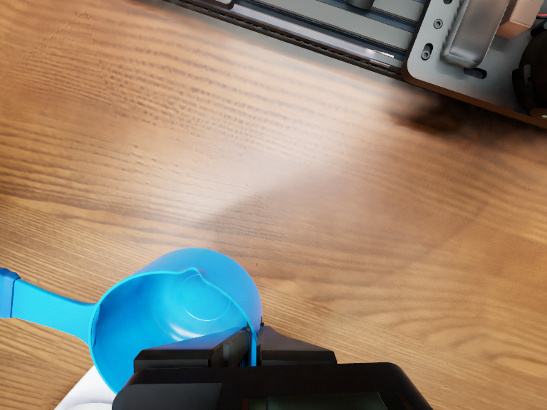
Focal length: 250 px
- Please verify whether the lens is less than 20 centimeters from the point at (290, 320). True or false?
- False
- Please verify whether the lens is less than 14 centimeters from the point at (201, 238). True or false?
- False
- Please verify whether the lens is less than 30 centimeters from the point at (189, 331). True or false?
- True
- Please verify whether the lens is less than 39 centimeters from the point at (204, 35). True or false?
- True
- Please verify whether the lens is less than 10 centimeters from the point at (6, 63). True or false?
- False
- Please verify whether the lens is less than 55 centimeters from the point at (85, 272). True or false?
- True
